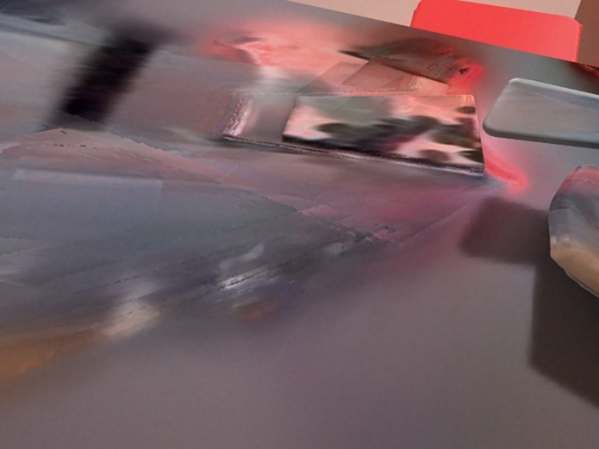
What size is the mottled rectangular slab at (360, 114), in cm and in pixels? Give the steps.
Real size ≈ 26.3 cm
Edge pixels: (293, 104), (479, 134)
Size in the image = √((479 - 293)² + (134 - 104)²) = 188 px
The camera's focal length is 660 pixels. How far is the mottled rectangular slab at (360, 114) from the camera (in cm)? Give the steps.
Depth = focal length · real size / size in the image = 660 · 26.3 / 188 = 92.3 cm
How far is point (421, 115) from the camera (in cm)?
93.7
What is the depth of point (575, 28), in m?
1.31
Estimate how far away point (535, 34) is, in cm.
130.5
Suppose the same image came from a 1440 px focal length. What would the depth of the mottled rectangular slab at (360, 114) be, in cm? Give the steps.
Depth = focal length · real size / size in the image = 1440 · 26.3 / 188 = 201.4 cm
